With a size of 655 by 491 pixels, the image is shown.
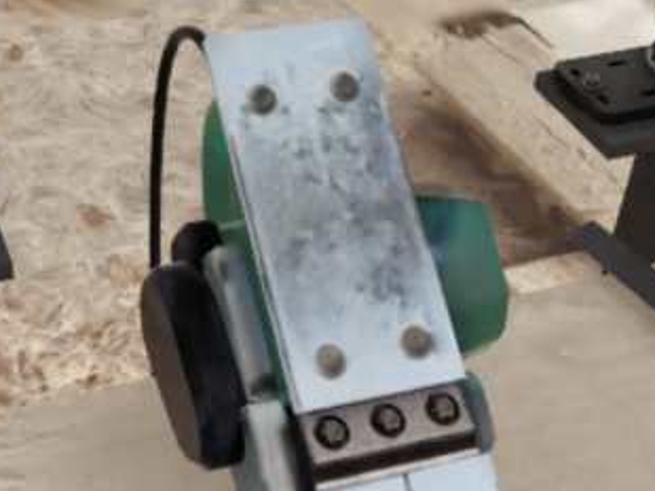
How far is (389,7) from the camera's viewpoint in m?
2.34

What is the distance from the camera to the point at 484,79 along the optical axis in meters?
2.12

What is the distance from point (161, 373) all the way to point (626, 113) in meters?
0.46

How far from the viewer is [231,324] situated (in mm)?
543

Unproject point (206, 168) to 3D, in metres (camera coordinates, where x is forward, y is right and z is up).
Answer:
(0.659, -0.060, 0.038)

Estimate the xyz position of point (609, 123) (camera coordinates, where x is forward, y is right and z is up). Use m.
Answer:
(0.921, 0.186, 0.081)

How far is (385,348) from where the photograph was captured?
54.2 cm

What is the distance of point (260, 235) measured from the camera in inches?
21.18

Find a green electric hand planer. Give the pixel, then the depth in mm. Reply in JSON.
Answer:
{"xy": [330, 441], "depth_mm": 525}

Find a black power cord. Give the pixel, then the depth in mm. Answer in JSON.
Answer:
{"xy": [172, 43], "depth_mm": 712}

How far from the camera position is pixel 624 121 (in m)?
0.93

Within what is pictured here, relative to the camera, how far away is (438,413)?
54.3 cm

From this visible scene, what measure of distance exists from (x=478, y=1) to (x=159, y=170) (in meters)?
1.59

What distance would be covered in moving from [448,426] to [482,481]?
25 mm

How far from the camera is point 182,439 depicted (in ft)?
1.82

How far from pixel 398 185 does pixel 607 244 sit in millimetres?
292

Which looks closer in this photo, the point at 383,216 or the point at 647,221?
the point at 383,216
